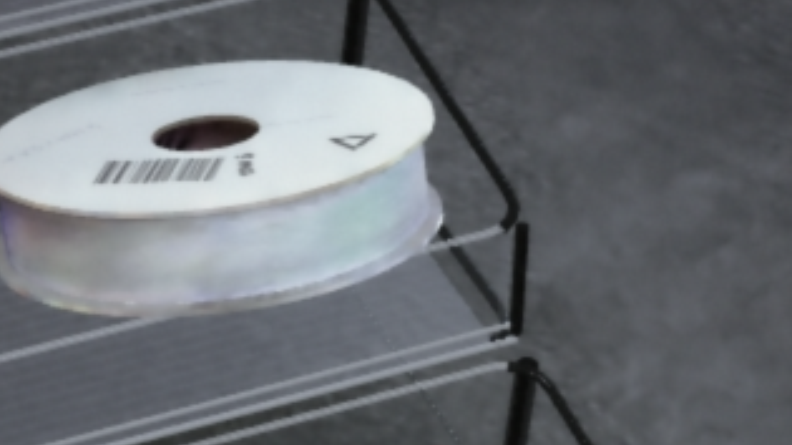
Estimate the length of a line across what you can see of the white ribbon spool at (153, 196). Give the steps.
Real size: about 7.6 cm
Edges: (0, 218), (424, 159)
Size in pixels = sqrt((424 - 0)^2 + (218 - 159)^2) = 428 px
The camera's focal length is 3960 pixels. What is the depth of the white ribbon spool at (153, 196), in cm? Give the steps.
Distance from the camera = focal length * real size / size in pixels = 3960 * 7.6 / 428 = 70.3 cm
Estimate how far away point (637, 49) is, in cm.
86.2
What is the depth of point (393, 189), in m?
0.69
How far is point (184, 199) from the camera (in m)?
0.68
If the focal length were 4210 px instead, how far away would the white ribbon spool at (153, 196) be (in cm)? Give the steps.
Distance from the camera = focal length * real size / size in pixels = 4210 * 7.6 / 428 = 74.8 cm
